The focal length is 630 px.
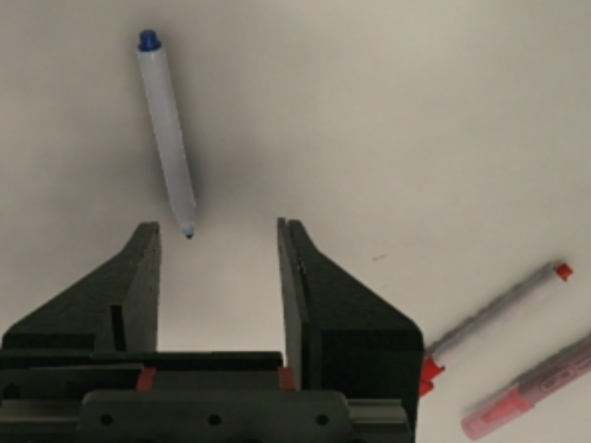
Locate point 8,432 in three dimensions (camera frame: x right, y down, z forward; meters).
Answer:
(-0.054, 0.040, 0.116)

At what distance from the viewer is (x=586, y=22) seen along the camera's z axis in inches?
8.65

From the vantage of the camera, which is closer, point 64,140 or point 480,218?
point 64,140

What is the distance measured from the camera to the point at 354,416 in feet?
0.412

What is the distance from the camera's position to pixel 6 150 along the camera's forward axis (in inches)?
8.92

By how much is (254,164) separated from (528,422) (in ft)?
0.792

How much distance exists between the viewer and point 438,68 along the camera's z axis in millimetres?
225

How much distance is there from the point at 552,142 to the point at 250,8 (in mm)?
128

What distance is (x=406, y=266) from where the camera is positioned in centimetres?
28.7

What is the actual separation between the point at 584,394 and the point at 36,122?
12.43 inches

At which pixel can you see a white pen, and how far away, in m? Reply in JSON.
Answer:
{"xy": [170, 166], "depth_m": 0.228}

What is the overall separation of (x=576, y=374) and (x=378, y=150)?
0.558ft

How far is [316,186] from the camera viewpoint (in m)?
0.253

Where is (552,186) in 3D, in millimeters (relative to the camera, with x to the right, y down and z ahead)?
(103, -14, 265)

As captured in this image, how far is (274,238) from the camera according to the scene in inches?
10.57

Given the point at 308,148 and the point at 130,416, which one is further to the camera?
the point at 308,148

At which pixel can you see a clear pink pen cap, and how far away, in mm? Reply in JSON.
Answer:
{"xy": [472, 424], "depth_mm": 356}

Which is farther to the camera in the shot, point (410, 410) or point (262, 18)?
point (262, 18)

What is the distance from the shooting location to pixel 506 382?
351 millimetres
